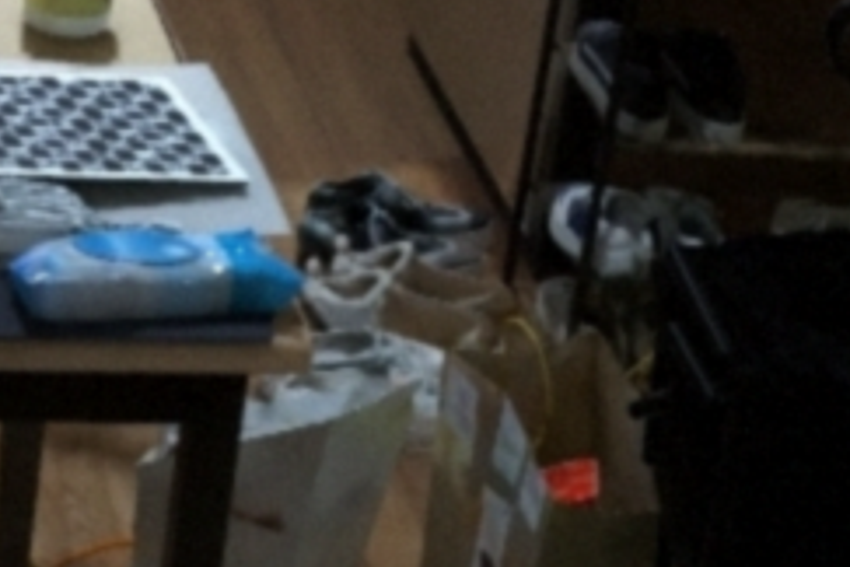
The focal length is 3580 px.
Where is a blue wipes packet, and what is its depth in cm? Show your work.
Location: (117, 257)
Edges: (14, 279), (289, 268)
Size in the image = √((289 − 14)² + (279 − 268)²) = 275 px
Physical size ≈ 22.7 cm
Distance = focal length × physical size / size in the image = 3580 × 22.7 / 275 = 295.5 cm
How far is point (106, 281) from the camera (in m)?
2.845
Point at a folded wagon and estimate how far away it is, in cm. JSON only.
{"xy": [785, 428], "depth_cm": 301.3}
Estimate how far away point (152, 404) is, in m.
2.918
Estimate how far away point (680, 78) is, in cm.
434.9
